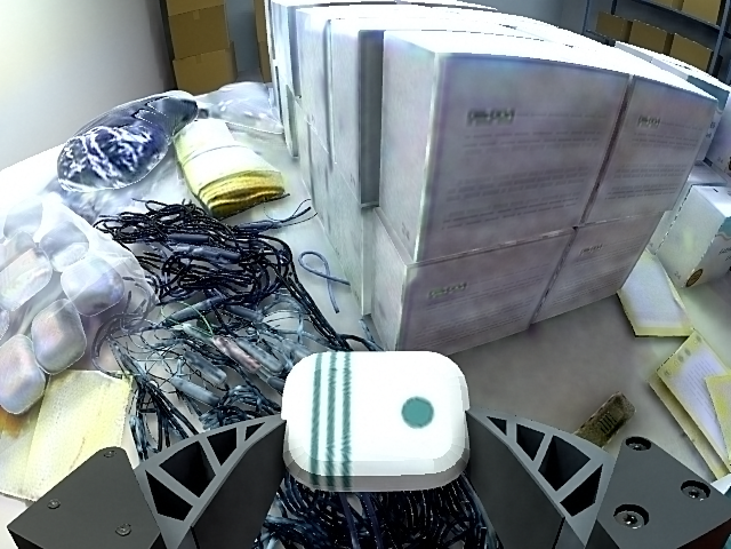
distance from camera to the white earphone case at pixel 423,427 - 10.2 centimetres
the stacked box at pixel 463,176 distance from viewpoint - 13.5 centimetres
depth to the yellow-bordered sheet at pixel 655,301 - 25.2 centimetres
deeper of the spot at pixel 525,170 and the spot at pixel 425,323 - the spot at pixel 425,323
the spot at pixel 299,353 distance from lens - 21.8 centimetres
